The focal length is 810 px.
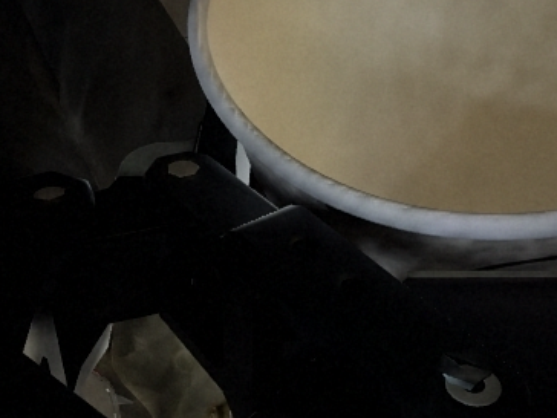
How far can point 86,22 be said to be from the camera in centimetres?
42.9

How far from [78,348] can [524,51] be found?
0.11m

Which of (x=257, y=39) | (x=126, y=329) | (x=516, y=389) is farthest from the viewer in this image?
(x=126, y=329)

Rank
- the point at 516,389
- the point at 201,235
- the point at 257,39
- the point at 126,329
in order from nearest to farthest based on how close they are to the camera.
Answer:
the point at 516,389
the point at 201,235
the point at 257,39
the point at 126,329

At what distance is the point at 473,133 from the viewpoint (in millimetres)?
194

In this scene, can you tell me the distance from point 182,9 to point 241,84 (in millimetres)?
282

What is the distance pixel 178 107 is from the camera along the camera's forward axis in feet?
1.67

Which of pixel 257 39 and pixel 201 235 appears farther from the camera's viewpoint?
pixel 257 39

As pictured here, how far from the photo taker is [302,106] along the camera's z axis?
6.75 inches

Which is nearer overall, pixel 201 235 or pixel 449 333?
pixel 449 333

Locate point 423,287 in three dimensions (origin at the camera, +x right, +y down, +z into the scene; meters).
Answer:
(0.018, 0.010, 0.102)

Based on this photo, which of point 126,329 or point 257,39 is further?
point 126,329

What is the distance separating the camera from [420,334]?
0.274 feet

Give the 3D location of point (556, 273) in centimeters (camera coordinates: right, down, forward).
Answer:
(3.6, 0.8, 10.4)

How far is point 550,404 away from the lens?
82mm

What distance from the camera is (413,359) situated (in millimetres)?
80

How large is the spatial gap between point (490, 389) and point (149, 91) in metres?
0.43

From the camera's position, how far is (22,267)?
100mm

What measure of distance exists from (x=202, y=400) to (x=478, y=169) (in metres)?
0.22

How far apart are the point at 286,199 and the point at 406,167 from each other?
91 millimetres

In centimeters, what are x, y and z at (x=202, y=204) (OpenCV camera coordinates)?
(-1.0, -0.1, 11.1)

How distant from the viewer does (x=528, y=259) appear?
0.11 meters

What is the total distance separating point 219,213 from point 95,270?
0.02 meters
